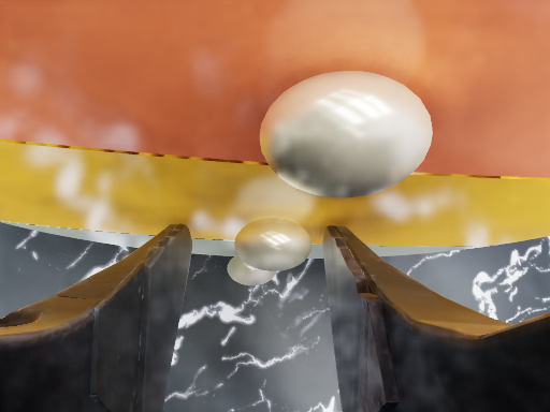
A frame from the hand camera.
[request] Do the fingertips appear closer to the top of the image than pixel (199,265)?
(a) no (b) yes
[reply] (b)
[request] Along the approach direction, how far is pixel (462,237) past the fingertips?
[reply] 7 mm
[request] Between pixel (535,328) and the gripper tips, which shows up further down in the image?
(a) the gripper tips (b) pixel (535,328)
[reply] (b)
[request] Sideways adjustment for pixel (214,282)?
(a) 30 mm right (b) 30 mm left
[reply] (b)
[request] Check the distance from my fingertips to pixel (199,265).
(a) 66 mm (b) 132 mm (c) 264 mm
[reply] (b)
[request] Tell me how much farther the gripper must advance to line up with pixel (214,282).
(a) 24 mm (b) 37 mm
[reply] (b)
